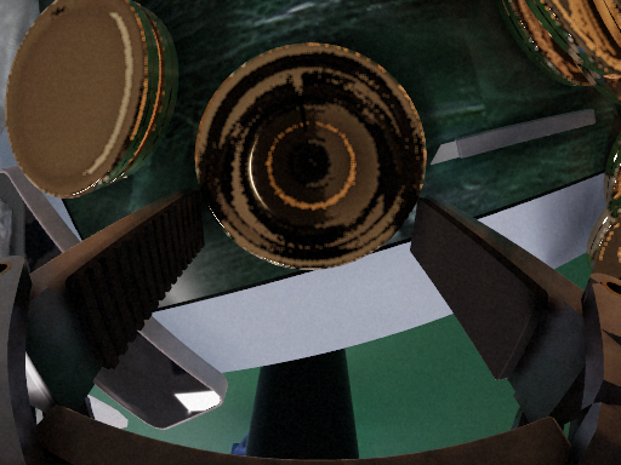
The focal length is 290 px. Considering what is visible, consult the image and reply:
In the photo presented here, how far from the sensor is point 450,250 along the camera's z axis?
7.0 centimetres

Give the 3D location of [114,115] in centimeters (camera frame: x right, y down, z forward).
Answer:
(-5.8, -3.4, 6.8)

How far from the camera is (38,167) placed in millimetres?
72

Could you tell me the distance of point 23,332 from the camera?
21mm

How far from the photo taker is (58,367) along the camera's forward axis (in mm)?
31

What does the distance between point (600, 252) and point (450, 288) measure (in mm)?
112

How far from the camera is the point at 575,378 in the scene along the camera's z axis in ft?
0.09

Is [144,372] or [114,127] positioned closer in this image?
[114,127]

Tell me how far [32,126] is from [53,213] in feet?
0.15

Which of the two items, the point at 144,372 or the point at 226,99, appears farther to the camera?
the point at 144,372

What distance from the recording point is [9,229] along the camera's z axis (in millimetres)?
87

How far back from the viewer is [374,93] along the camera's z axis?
80 millimetres

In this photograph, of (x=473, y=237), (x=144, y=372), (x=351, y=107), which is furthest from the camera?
(x=144, y=372)

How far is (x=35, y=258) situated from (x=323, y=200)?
13.5 centimetres

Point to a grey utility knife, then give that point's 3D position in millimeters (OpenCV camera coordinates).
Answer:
(565,121), at (107, -47, 84)

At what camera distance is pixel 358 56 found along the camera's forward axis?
0.07 meters

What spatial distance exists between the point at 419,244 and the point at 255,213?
5.5cm

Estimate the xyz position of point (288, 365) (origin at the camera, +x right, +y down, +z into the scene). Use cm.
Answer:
(-3.8, 22.6, 46.6)
